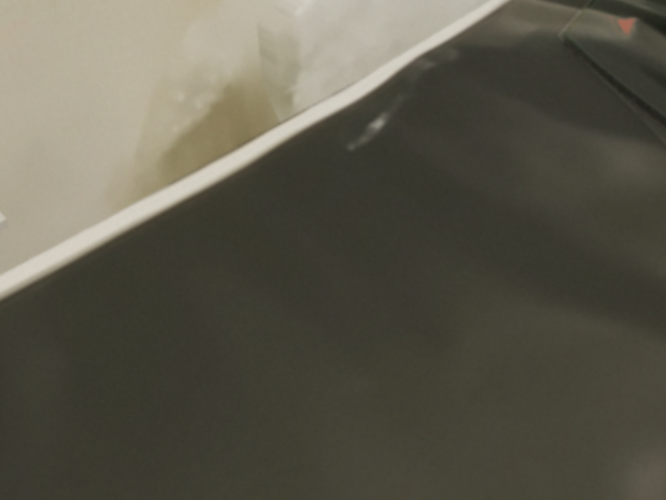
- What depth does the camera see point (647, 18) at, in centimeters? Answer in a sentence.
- Point (647, 18) has a depth from the camera of 27.9 centimeters.
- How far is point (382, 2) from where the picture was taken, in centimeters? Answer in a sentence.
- In camera coordinates, point (382, 2) has a depth of 28.5 centimeters.
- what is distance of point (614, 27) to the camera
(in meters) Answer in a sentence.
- The depth of point (614, 27) is 0.274 meters.
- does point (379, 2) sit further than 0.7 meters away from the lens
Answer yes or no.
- No
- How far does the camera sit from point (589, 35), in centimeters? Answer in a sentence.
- From the viewpoint of this photo, point (589, 35) is 27.1 centimeters away.
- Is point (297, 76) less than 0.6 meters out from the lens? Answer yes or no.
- Yes
